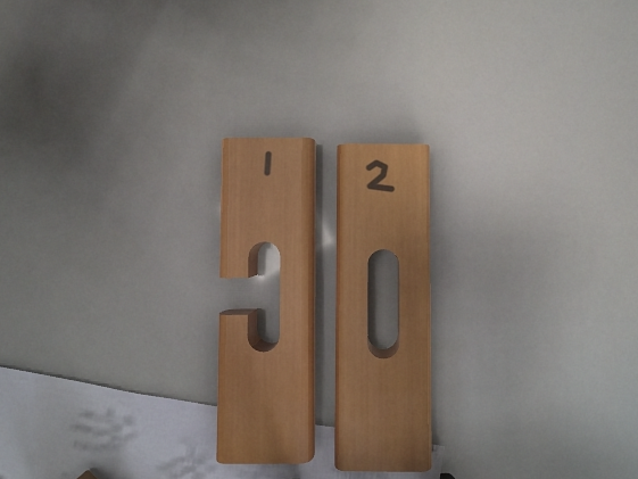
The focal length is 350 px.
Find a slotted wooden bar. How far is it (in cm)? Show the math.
Position in the image: (392, 436)
Edges: (383, 143), (383, 472)
Span in pixels = 472 - 143 = 329 px
True span ≈ 9.2 cm
Distance from the camera = focal length × true span / span in pixels = 350 × 9.2 / 329 = 9.8 cm
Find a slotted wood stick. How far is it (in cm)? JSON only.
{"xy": [273, 429], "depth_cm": 9.9}
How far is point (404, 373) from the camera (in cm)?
9.9
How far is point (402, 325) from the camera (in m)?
0.100
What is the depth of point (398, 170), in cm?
10.3
